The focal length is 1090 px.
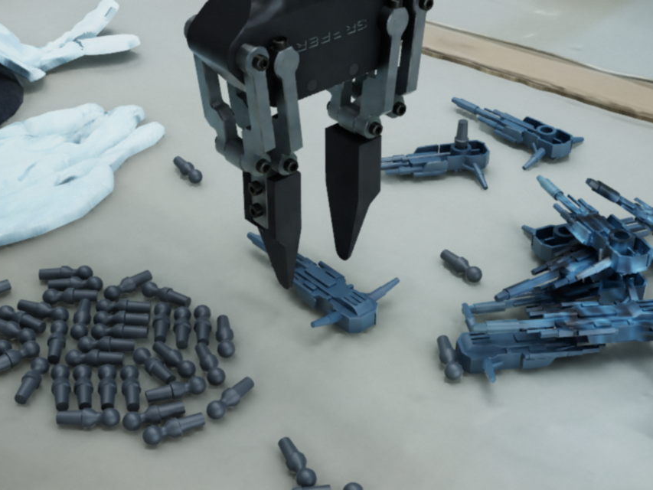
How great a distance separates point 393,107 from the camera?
427mm

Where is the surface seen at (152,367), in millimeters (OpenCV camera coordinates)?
(-67, 47, 418)

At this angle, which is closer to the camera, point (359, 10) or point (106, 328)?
point (359, 10)

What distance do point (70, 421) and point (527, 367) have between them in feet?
0.570

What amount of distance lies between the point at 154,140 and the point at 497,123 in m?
0.182

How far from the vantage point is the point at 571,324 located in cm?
41.5

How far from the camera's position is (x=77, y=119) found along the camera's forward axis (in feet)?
1.909

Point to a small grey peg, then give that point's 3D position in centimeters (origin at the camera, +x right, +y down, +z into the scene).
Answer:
[152, 413], at (-6.3, 6.1, 39.5)

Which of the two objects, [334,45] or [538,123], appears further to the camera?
[538,123]

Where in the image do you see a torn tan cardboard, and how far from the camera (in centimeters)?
[501,55], 66.1 centimeters

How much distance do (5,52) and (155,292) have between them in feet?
0.746

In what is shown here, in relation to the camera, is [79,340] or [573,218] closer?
[79,340]

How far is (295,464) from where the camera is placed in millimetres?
375

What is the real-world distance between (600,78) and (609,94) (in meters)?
0.021

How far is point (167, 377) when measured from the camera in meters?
0.413

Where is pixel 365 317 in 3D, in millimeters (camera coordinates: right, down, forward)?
(16, 29, 439)

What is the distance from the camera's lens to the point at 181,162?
54.6cm

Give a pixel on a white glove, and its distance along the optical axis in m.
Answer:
[40,152], 0.552 m

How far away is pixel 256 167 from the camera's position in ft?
1.282

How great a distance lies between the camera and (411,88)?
0.419 meters
